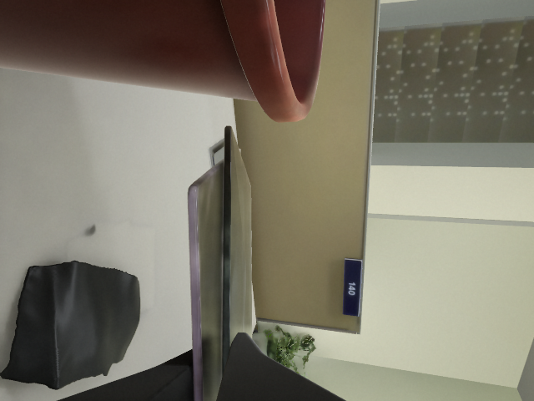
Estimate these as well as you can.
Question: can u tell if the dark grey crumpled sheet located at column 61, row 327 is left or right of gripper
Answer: Going by the photo, left.

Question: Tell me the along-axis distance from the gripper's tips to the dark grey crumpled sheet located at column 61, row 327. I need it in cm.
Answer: 24.8 cm.

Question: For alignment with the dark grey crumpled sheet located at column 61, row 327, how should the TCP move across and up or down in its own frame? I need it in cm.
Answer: Move the gripper 20.7 cm left and 12.1 cm down.

